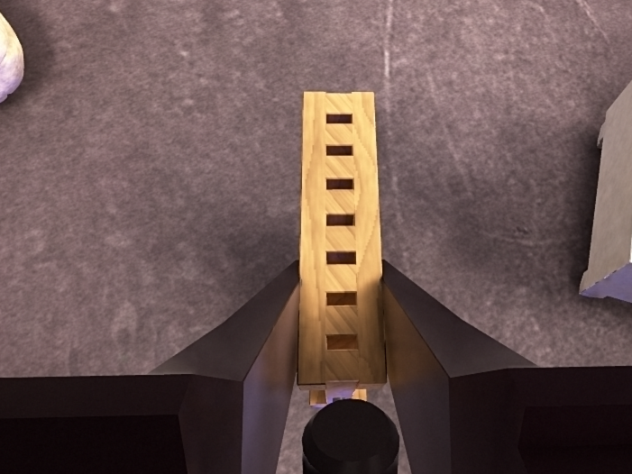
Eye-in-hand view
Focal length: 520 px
Question: Depth of the rack located at 343,129 from the viewer? [millimeters] Answer in JSON.
Answer: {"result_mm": 140}

Question: How far back from the lens is point 32,51? [millimeters] Answer in JSON.
Answer: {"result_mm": 306}

Question: Work out how far the rack located at 343,129 is from point 66,253. [millimeters] Answer in JSON.
Answer: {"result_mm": 179}

Question: Say how far point 587,239 is from point 224,217. [millimeters] Answer in JSON.
Answer: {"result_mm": 181}

Question: Of point 537,13 and point 66,253, which lies nearer to the camera? Answer in JSON.
Answer: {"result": "point 66,253"}

